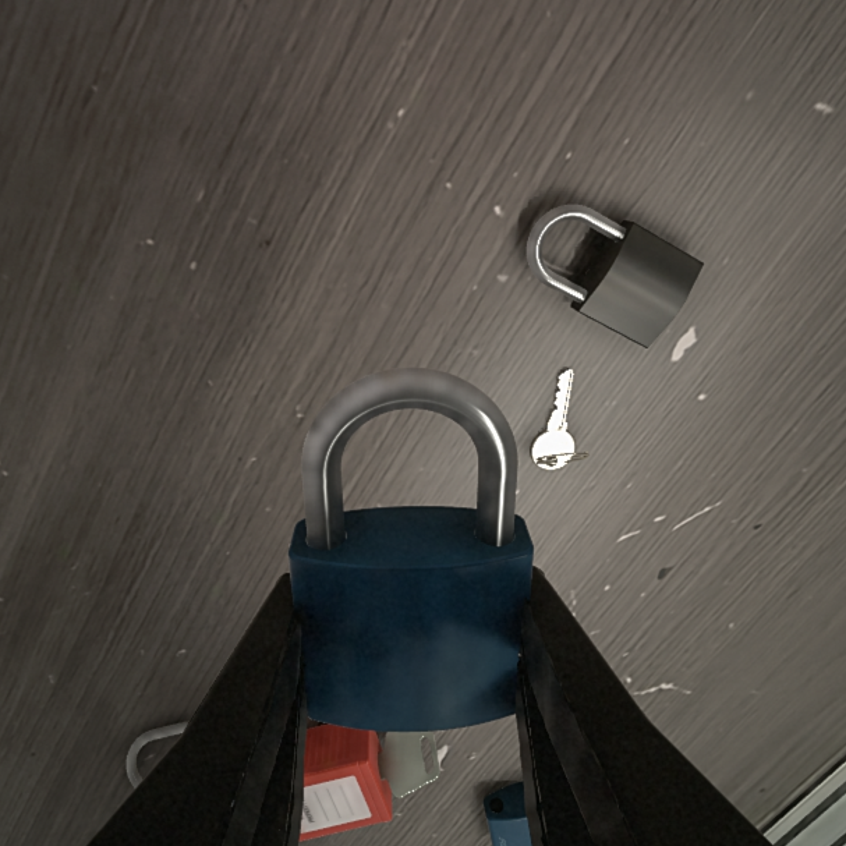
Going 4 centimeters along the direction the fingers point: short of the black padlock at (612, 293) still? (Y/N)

Y.

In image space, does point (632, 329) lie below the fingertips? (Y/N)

N.

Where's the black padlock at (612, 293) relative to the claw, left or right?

Right.

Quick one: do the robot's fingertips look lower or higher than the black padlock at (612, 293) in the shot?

Lower.

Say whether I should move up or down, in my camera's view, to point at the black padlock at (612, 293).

Up.

